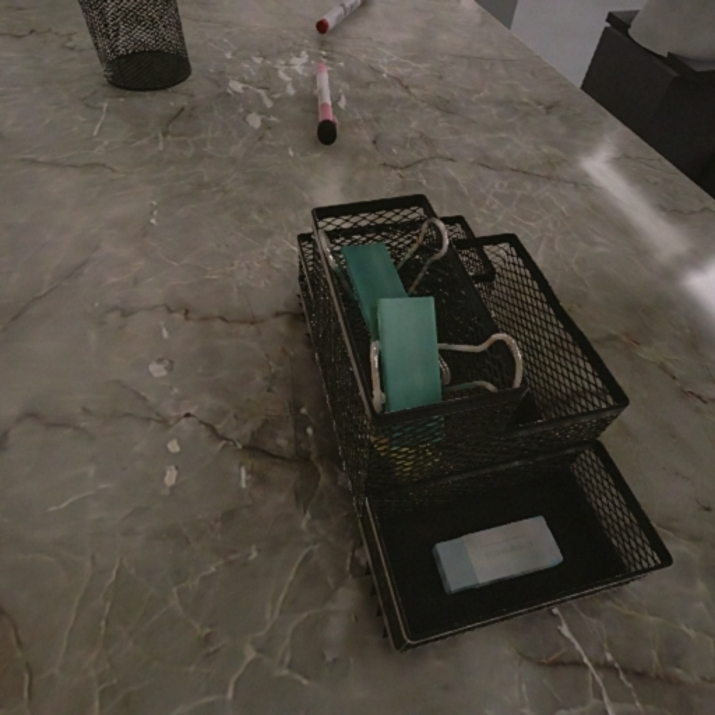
1. Which is at a greater distance from the camera, the black mesh pen cup near (168, 74) or point (126, 482)?
I think the black mesh pen cup near (168, 74).
2. Which is at a greater distance from the camera, the white marker near (330, 23) or point (108, 542)?
I think the white marker near (330, 23).
3. Which is at a greater distance from the camera, point (616, 105) or the teal binder clip near (373, 260)?
I think point (616, 105).
4. Which is at a greater distance from the camera, point (555, 182) or the black mesh desk organizer near (527, 474)?
I think point (555, 182).
5. Which is at a greater distance from the camera, point (429, 603) or point (3, 327)?
I think point (3, 327).
6. Give me the range from the camera to the eraser near (493, 552). No need to be exact.
Its depth is about 20 cm.
7. Tell me the distance from the viewpoint to point (261, 658). No need to be exact.
18 cm.
